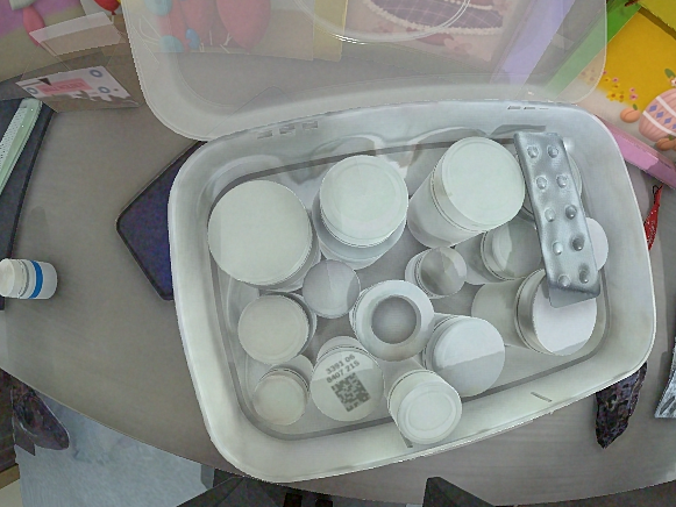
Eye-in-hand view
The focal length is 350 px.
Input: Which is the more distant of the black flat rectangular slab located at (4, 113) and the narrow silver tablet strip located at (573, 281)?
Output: The black flat rectangular slab
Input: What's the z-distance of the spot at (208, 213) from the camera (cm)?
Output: 15.7 centimetres
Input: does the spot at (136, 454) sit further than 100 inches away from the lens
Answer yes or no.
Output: No
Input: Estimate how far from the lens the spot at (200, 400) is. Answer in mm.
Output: 114 millimetres
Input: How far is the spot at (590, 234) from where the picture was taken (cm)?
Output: 14.1 centimetres
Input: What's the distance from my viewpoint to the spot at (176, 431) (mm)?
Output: 200 millimetres
